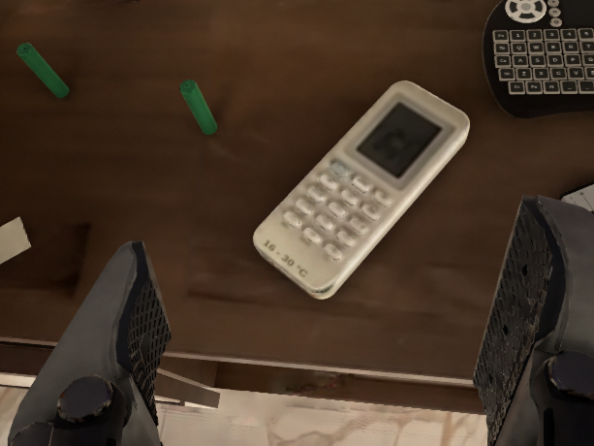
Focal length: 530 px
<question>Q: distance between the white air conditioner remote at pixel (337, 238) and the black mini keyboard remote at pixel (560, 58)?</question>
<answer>6.8 inches.</answer>
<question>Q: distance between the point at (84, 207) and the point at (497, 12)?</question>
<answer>11.3 inches.</answer>
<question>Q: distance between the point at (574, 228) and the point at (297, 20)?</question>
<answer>12.7 inches.</answer>
